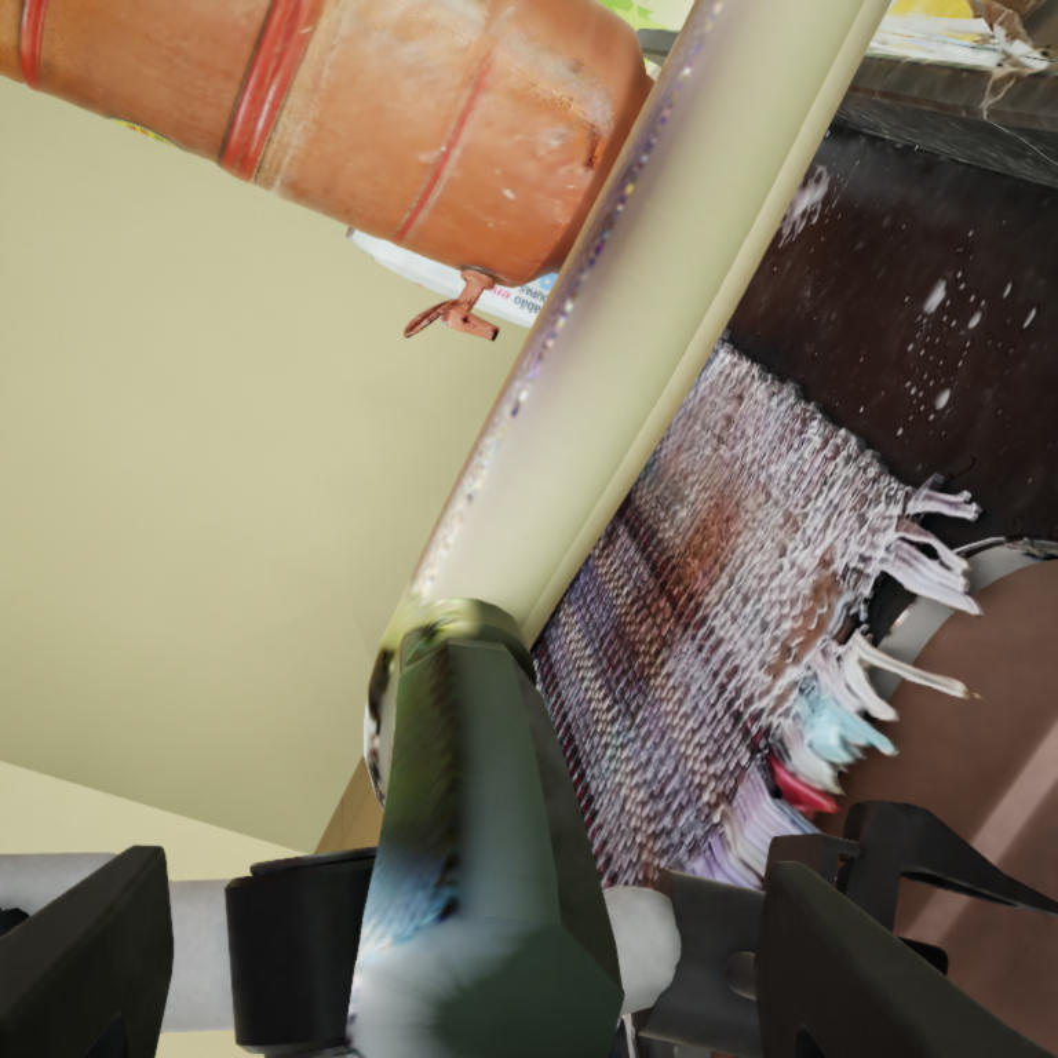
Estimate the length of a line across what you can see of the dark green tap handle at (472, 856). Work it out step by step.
Actual size ≈ 2.0 cm
Edge pixels: (378, 843), (597, 874)
Size in the image = sqrt((597 - 378)^2 + (874 - 843)^2) = 221 px
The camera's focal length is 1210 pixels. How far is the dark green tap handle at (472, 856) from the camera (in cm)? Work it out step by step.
Distance from the camera = focal length * actual size / size in the image = 1210 * 2.0 / 221 = 11.0 cm
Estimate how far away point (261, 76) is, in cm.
75.0
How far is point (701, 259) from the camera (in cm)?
14.2
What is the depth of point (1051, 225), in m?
0.51
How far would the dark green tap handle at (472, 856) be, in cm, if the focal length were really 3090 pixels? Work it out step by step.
Distance from the camera = focal length * actual size / size in the image = 3090 * 2.0 / 221 = 28.0 cm
